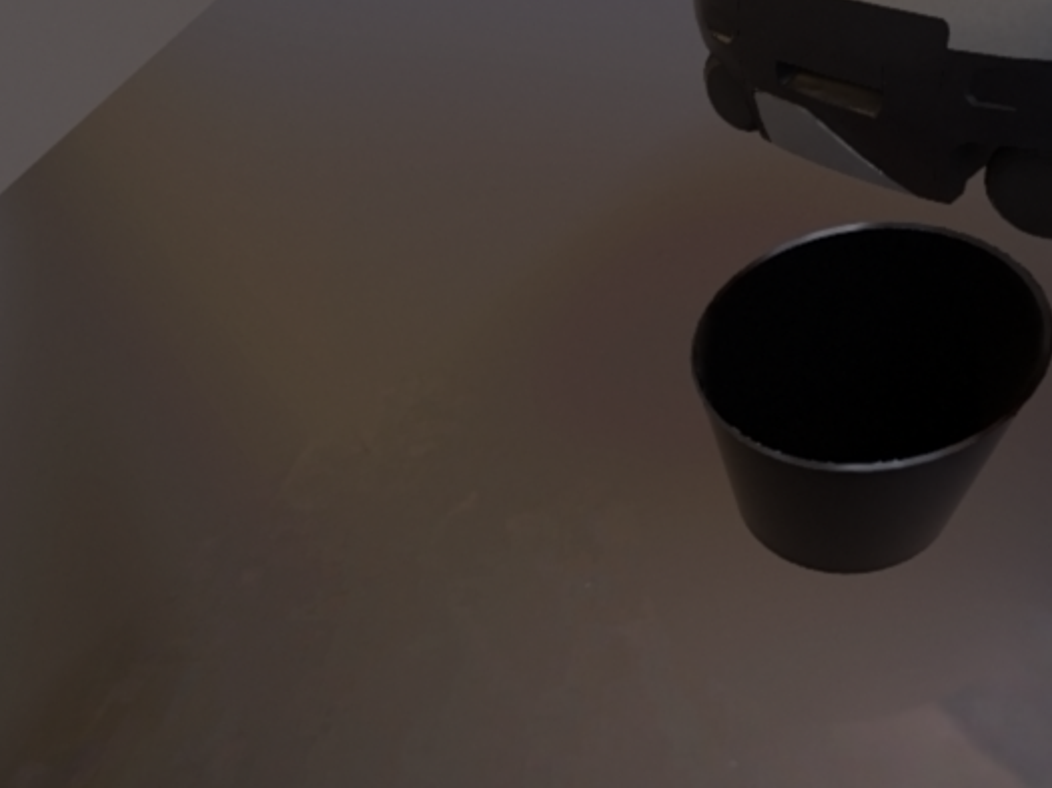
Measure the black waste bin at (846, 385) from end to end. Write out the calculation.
Real size: about 26.9 cm
Opposite edges: (719, 289), (983, 465)
Size in the image = sqrt((983 - 719)^2 + (465 - 289)^2) = 317 px
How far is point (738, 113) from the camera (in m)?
1.050
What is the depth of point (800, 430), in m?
0.831
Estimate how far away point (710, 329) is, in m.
0.658
